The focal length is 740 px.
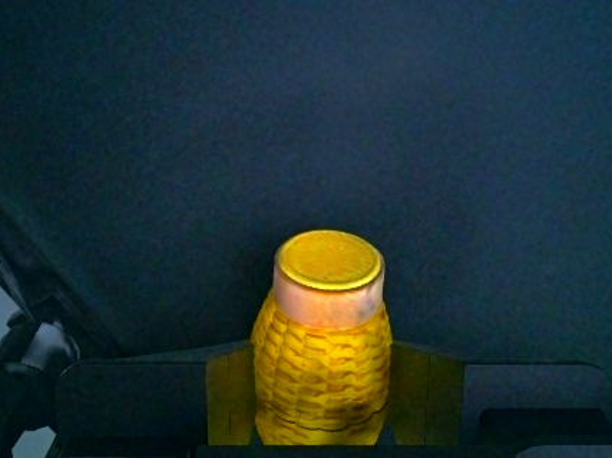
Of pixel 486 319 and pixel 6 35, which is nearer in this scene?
pixel 6 35

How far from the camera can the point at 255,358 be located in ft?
0.623

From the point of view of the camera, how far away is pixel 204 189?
0.704 feet

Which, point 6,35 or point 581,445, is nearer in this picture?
point 581,445

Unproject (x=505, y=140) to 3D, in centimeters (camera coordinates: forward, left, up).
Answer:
(21.0, -5.6, 2.5)

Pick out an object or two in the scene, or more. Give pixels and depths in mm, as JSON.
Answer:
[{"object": "toy corn cob", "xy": [330, 325], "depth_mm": 175}]

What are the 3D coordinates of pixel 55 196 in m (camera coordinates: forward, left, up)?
(0.215, 0.073, 0.009)

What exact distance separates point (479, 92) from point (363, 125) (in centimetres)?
3.3

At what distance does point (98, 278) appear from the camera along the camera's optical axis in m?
0.226

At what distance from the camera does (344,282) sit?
172 mm

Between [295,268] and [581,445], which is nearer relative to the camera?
[581,445]

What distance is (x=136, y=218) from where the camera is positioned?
0.716 ft

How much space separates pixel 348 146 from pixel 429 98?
26mm

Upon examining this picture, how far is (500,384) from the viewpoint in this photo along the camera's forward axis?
0.140 metres

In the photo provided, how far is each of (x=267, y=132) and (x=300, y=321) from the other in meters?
0.059

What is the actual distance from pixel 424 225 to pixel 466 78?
0.045m

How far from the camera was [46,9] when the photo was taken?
19.2cm

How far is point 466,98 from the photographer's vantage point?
0.205m
